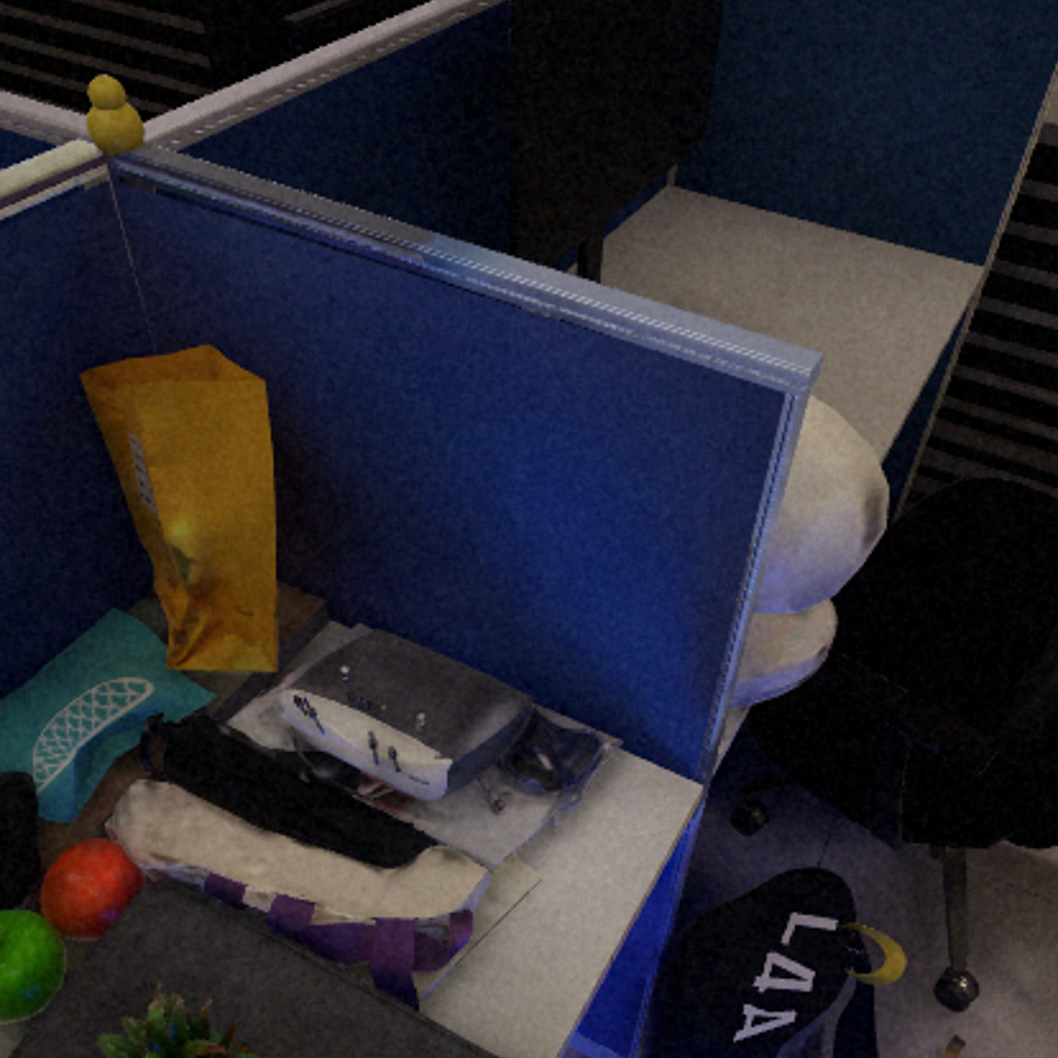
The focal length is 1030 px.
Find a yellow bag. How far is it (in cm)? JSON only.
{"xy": [169, 476], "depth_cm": 87.7}
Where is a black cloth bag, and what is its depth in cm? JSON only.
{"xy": [302, 790], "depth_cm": 88.7}
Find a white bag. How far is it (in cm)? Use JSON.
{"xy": [384, 926], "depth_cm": 81.5}
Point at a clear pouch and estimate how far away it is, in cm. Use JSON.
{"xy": [497, 831], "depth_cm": 90.0}
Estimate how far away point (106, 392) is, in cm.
89.4
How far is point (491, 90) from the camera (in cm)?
130.1
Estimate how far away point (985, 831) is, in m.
1.308
